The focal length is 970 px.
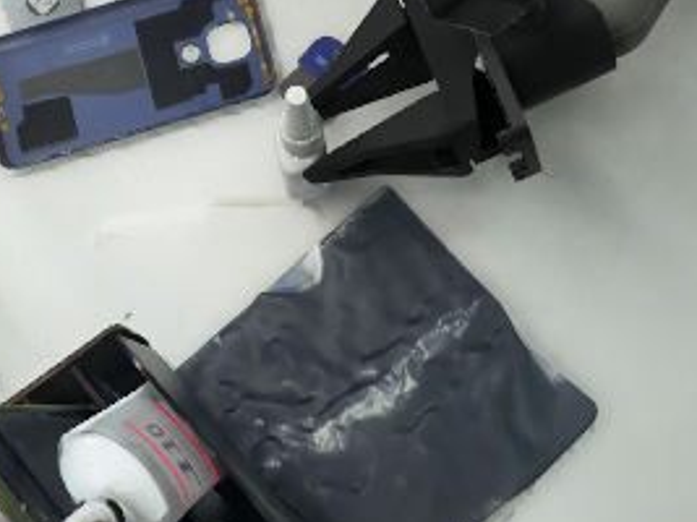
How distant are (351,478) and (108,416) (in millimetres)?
159

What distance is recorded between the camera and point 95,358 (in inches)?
17.29

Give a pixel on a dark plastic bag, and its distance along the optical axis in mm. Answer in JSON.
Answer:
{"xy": [416, 416], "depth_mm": 486}

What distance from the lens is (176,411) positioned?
0.422 metres

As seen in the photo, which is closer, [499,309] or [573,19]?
[573,19]

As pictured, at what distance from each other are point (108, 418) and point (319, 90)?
0.188 meters

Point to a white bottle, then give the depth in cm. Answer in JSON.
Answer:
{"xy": [296, 189], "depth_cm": 48.7}

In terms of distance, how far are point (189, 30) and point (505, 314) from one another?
23.1 cm

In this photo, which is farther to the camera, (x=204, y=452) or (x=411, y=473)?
(x=411, y=473)

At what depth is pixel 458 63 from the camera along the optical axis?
1.404 feet

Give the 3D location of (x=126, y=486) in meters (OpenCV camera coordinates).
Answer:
(-0.075, 0.077, 0.322)

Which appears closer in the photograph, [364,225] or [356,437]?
[356,437]

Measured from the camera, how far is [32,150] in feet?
1.737

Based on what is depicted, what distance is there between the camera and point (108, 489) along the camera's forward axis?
32.0 centimetres

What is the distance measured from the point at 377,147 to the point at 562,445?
17.8 cm

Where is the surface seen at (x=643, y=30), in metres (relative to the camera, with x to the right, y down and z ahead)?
(0.129, -0.101, 0.446)

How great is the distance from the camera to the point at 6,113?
1.751 ft

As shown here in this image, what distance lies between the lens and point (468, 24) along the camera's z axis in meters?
0.371

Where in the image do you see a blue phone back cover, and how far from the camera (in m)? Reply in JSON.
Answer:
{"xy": [137, 79], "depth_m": 0.534}

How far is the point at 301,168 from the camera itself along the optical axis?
46.2 cm
